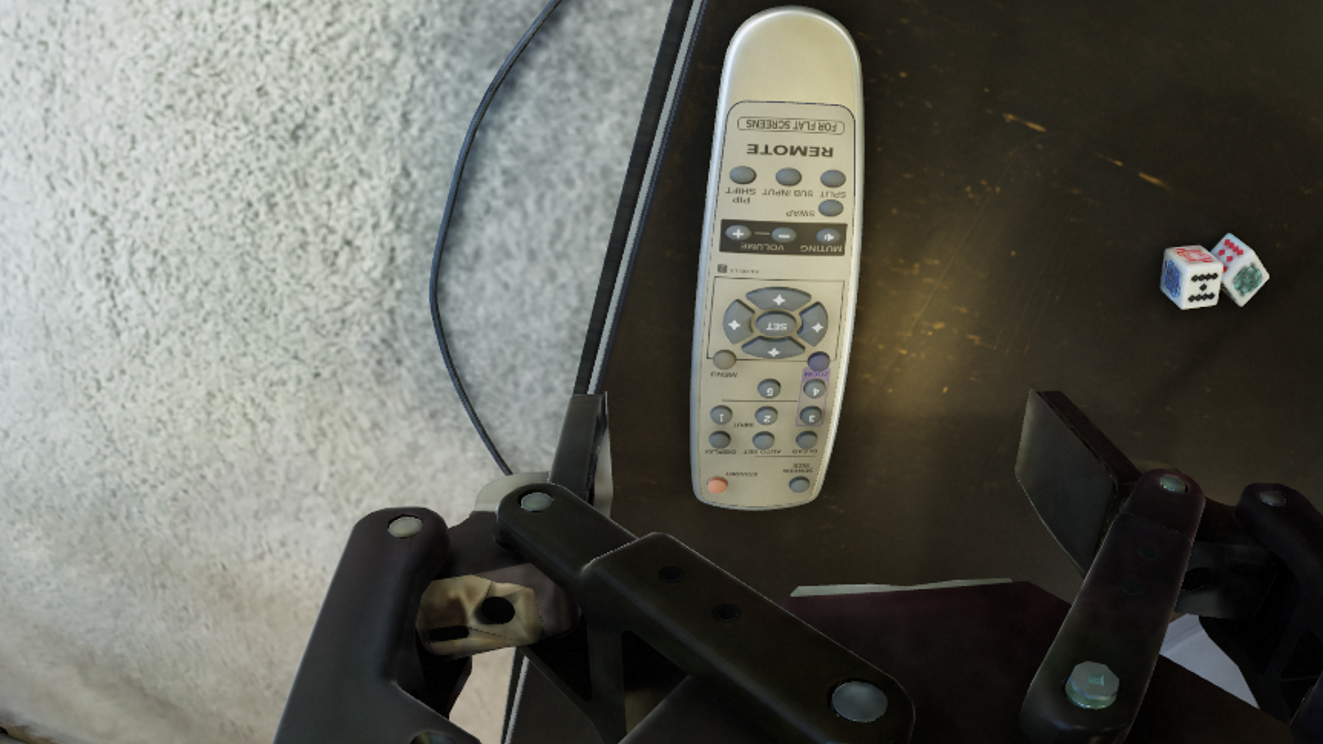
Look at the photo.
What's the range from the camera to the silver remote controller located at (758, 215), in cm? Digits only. 21.0
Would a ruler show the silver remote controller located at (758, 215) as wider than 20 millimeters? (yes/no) yes
